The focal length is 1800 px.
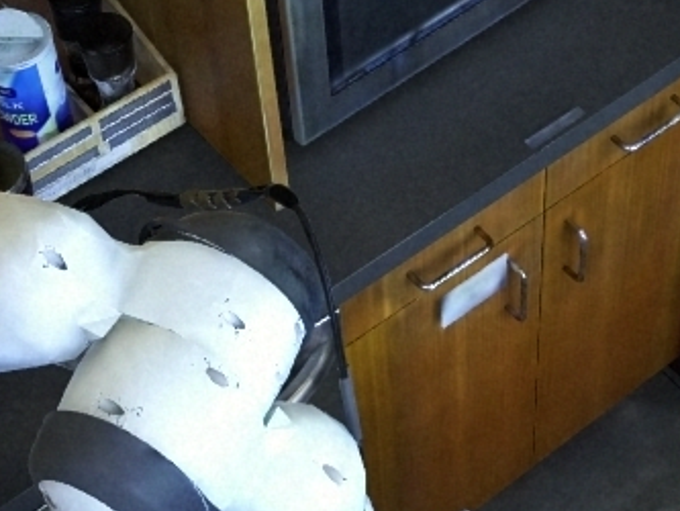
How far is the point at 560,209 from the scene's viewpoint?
2.131 m

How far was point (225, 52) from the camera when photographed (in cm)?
179.9

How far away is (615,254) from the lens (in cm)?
230.9

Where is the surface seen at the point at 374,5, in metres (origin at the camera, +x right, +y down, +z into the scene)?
(0.036, -0.262, 1.883)

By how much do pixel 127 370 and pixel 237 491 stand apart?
10.5 cm

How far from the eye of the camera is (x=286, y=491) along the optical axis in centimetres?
109.3

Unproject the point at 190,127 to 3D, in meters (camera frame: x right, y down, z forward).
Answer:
(-0.165, -0.142, 2.010)

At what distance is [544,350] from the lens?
2354 mm

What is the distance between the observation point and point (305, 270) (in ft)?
3.614

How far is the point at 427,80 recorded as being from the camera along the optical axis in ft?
6.667

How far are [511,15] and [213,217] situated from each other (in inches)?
41.38

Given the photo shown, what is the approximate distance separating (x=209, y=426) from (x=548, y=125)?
1015 mm

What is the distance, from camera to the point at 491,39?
2064mm
